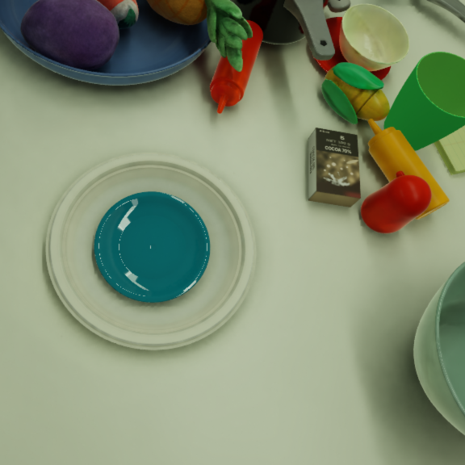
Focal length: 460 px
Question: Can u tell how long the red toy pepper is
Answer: It's about 6.7 cm long.

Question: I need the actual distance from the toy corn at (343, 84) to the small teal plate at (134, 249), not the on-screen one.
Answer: I'd say 27.9 cm.

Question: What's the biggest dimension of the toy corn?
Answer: 7.7 cm end to end.

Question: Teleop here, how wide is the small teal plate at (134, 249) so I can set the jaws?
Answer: About 9.9 cm, judging by the image.

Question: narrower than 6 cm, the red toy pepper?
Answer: Yes

